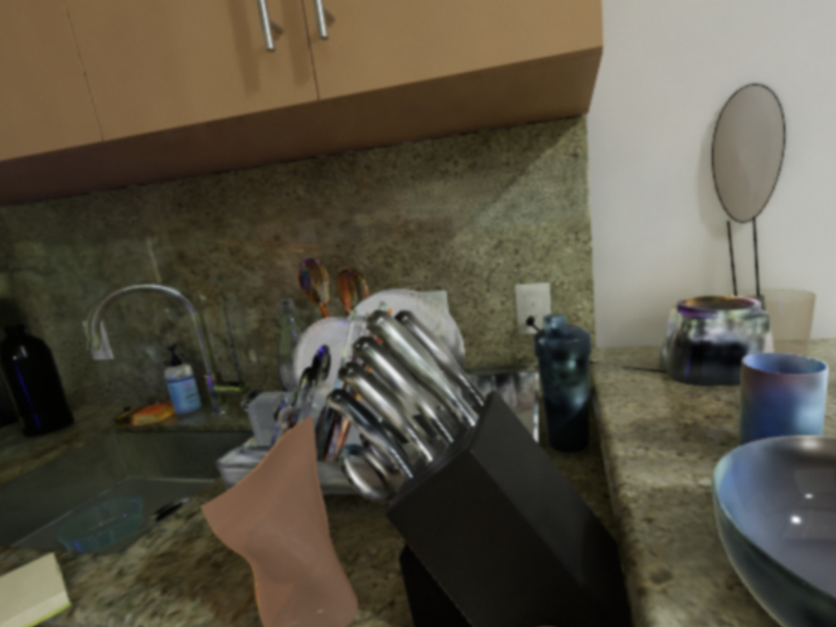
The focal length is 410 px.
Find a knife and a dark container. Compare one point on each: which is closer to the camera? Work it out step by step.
Knife: at (380, 356), depth ≈ 37.6 cm
Dark container: at (572, 434), depth ≈ 69.2 cm
Depths: 37.6 < 69.2
Answer: knife
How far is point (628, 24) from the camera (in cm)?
76.3
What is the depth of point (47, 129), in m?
0.686
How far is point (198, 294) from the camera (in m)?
1.062
